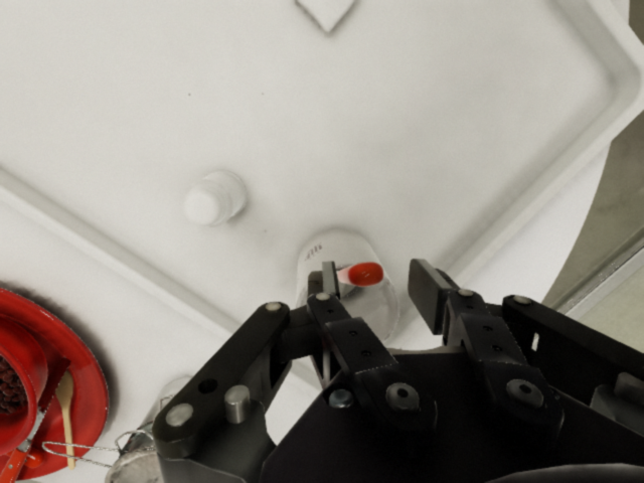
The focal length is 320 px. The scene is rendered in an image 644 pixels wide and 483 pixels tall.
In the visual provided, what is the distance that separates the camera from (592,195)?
0.33 meters

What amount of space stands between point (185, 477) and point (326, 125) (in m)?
0.28

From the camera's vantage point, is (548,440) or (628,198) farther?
(628,198)

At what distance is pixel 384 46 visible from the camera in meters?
0.28

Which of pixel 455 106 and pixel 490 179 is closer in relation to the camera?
pixel 455 106

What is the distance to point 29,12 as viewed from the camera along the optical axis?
254mm

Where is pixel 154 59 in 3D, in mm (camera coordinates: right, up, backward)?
(-141, 153, -269)

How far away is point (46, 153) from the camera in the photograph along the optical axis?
28.7cm

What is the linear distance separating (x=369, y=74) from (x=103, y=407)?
0.44 meters

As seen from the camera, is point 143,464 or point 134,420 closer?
point 143,464

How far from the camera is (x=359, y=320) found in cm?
9.7

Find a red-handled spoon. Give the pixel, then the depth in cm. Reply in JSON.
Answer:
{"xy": [362, 272], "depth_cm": 15.2}

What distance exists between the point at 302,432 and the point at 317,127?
267 millimetres

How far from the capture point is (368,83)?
284 mm

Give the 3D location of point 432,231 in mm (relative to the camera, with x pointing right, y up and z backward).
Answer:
(114, 10, -330)

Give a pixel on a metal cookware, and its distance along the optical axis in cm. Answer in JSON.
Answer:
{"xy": [144, 442], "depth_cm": 28.9}

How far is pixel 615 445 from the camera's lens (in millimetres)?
65

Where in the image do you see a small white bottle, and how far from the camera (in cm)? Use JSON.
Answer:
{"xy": [217, 186], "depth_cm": 25.3}

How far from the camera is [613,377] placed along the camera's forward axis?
3.41 inches

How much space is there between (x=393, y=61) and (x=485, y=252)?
0.20 m
